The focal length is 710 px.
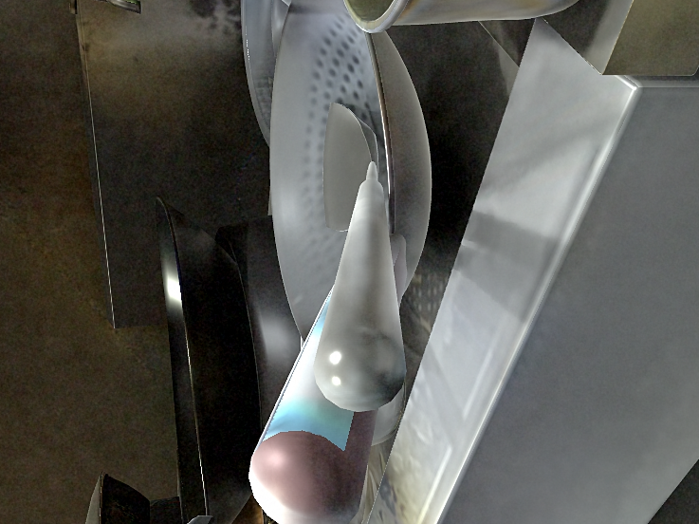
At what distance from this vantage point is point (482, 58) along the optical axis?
440 mm

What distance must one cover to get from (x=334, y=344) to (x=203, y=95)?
37.66 inches

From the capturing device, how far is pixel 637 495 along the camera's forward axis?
51.7cm

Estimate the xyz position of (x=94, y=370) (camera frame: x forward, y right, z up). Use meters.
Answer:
(1.526, -0.546, -0.233)

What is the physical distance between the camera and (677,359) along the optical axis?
0.404 m

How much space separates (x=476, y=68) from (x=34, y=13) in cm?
80.1

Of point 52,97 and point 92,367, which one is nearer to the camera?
point 52,97

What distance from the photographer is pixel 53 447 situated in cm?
166.6

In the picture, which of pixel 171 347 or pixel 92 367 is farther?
pixel 92 367

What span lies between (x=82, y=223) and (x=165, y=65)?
399 mm

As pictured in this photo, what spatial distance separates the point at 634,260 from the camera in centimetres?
33.4

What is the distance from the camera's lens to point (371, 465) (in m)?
0.709

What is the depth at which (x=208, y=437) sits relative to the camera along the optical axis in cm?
70.7

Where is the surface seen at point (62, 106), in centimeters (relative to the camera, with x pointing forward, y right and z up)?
(110.9, -44.8, 24.2)

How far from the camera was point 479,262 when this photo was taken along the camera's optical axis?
379 millimetres

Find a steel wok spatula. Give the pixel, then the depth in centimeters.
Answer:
(357, 377), 15.3 centimeters

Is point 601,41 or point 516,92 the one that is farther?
point 516,92

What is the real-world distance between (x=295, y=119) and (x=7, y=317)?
3.252ft
